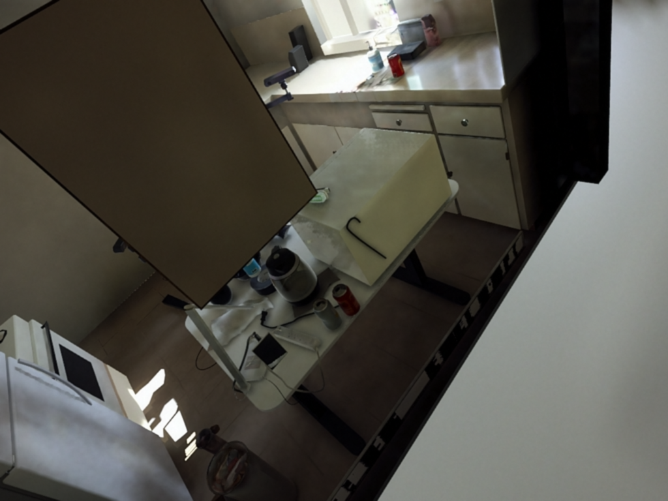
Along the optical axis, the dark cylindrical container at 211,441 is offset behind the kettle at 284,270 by 0.23 m.
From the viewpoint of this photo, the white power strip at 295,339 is 1.40 m away.
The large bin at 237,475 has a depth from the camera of 1.50 m.
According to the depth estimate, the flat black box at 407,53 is 2.23 m from the camera.
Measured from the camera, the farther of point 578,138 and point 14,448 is point 578,138.
